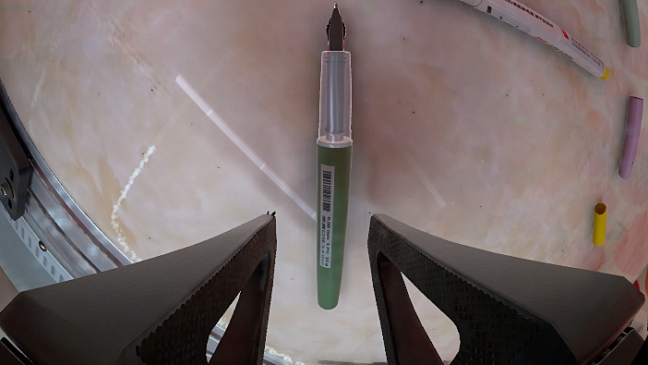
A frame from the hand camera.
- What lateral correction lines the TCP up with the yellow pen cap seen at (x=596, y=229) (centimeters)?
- Should be 20.4 cm right.
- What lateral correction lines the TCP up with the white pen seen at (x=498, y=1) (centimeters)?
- Should be 6.2 cm right.
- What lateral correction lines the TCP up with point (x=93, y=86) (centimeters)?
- Should be 10.1 cm left.
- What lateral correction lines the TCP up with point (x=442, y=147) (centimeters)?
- Should be 4.7 cm right.
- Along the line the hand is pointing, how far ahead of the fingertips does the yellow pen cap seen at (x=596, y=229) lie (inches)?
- 0.3 in more.
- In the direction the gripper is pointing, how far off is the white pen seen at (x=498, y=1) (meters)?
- That'd be 0.006 m.
